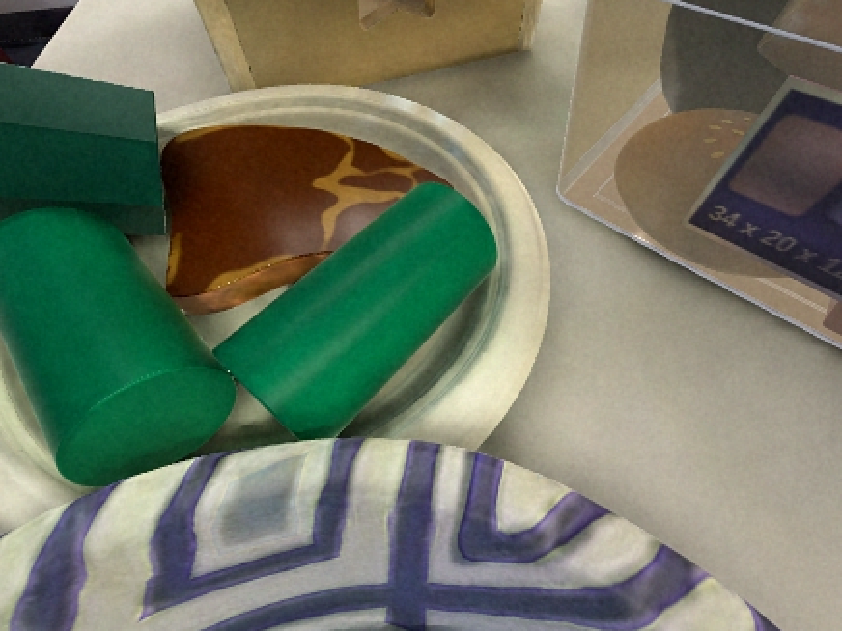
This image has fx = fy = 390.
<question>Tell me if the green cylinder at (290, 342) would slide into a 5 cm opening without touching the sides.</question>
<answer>Yes</answer>
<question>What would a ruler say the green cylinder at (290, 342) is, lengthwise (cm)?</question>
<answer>5.8</answer>
